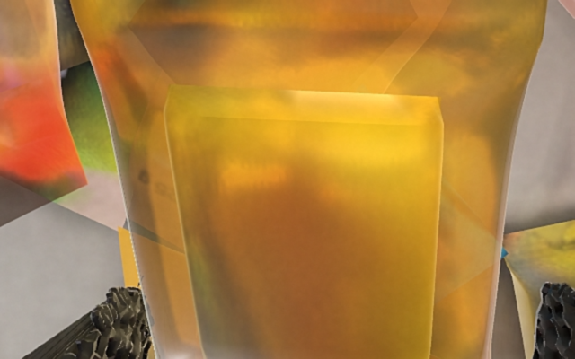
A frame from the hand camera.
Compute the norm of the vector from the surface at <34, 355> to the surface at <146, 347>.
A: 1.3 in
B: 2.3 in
A
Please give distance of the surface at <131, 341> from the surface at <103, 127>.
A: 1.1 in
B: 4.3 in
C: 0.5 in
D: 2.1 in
D
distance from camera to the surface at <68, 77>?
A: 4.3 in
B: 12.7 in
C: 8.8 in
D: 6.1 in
A
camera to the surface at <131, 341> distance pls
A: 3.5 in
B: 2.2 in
A
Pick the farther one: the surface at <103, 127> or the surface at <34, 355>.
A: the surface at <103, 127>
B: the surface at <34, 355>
A
